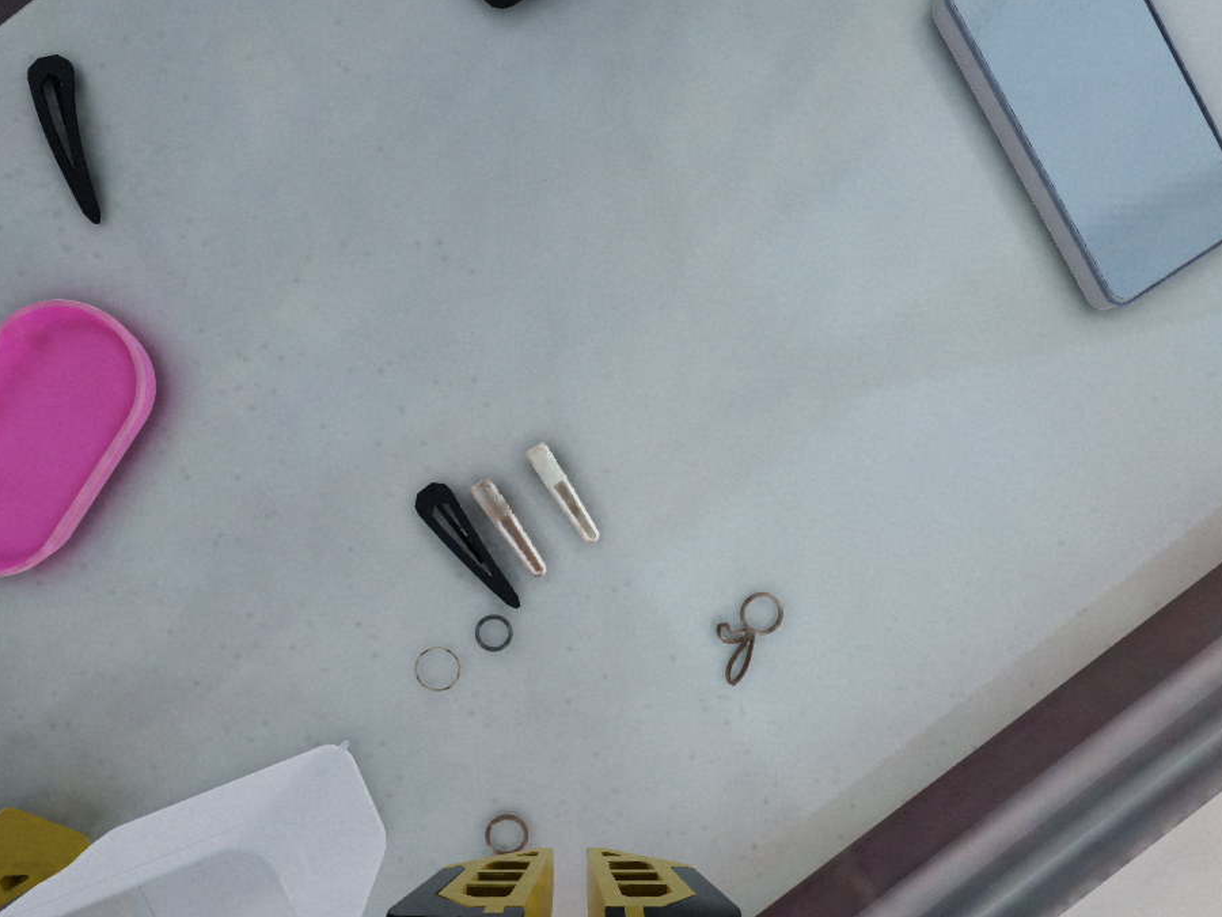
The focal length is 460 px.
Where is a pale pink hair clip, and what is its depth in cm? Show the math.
Location: (535, 565)
Edges: (478, 482), (543, 574)
Size in pixels = √((543 - 478)² + (574 - 482)²) = 113 px
True size ≈ 5.0 cm
Depth = focal length · true size / size in pixels = 460 · 5.0 / 113 = 20.4 cm
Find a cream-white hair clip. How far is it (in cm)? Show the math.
Location: (543, 455)
Edges: (533, 447), (596, 540)
Size in pixels = √((596 - 533)² + (540 - 447)²) = 112 px
True size ≈ 5.0 cm
Depth = focal length · true size / size in pixels = 460 · 5.0 / 112 = 20.5 cm
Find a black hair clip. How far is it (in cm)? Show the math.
Location: (477, 546)
Edges: (422, 489), (518, 595)
Size in pixels = √((518 - 422)² + (595 - 489)²) = 143 px
True size ≈ 6.4 cm
Depth = focal length · true size / size in pixels = 460 · 6.4 / 143 = 20.6 cm
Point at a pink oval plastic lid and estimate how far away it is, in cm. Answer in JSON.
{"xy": [31, 484], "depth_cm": 19.6}
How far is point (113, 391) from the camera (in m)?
0.195
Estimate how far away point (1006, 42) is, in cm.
19.5
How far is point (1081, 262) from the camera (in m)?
0.204
